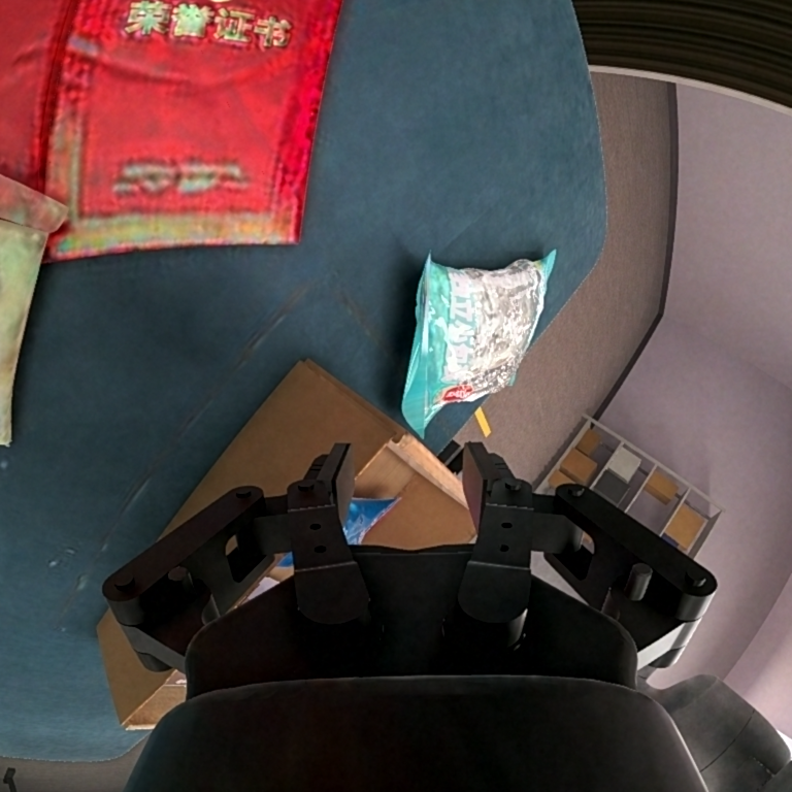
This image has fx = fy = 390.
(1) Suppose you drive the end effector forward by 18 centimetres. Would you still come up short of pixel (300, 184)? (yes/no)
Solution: no
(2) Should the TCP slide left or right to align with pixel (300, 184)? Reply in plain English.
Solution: Pixel (300, 184) lies to the gripper's left.
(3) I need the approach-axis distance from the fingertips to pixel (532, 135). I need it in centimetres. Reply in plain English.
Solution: The forward offset of pixel (532, 135) from the gripper's fingertips along the tool axis is 22.6 centimetres.
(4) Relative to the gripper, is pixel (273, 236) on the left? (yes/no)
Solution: yes
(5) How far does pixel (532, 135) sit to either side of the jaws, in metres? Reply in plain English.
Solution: Measured left/right from the fingertips, pixel (532, 135) sits 0.128 metres right.
